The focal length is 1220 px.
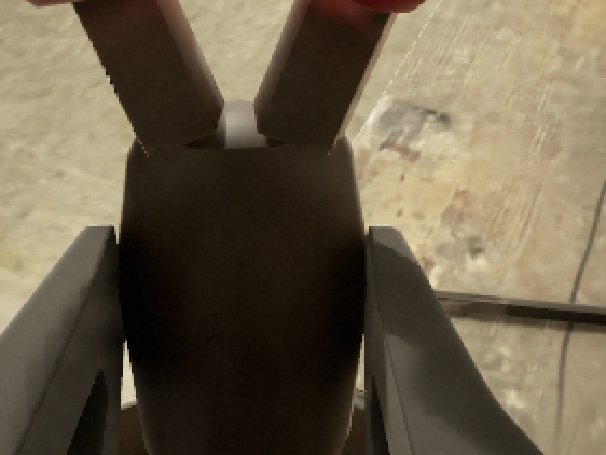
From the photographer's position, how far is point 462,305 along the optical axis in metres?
0.498

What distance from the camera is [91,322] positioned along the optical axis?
0.374ft

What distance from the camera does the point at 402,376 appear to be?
0.100 meters

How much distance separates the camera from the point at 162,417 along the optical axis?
13.6cm

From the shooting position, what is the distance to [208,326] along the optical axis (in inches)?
5.07

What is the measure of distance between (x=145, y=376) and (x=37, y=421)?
3.9 cm

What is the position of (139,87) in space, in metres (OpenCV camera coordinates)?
(-0.016, -0.014, 0.118)

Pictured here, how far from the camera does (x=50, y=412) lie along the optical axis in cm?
10.0

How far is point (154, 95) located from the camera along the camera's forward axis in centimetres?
11.8

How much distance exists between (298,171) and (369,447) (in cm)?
2.9

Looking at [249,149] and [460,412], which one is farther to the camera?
[249,149]

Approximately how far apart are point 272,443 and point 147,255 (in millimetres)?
26

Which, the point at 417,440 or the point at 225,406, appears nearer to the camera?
the point at 417,440

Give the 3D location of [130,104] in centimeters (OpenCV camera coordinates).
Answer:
(-1.7, -1.2, 11.9)

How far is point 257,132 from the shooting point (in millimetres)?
120

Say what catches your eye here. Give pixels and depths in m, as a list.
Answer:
- thin dark bar (555, 309): 0.492 m
- red pliers (287, 313): 0.128 m

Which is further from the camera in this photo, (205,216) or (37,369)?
(205,216)
